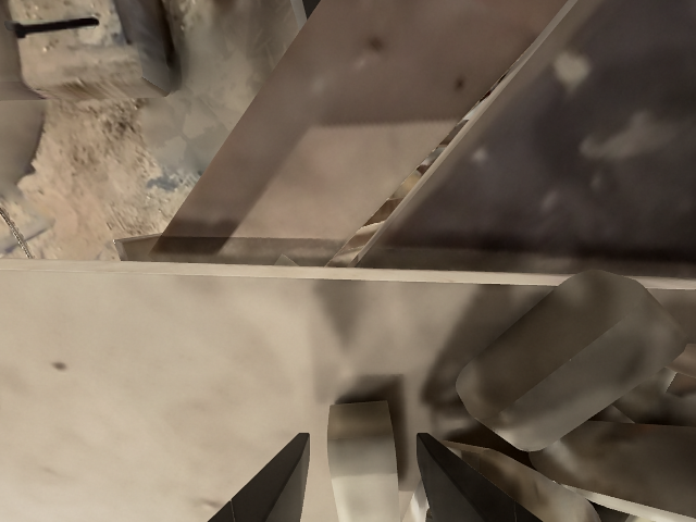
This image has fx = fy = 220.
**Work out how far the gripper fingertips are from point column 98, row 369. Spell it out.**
One hundred ten millimetres.

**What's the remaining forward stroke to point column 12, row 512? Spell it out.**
Thirty-eight millimetres.

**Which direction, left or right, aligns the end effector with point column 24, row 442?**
Left.

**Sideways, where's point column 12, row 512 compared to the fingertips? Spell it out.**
Left one hundred eighty-one millimetres.

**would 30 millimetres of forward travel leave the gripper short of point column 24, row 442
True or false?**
False.

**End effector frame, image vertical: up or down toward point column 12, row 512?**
Down.

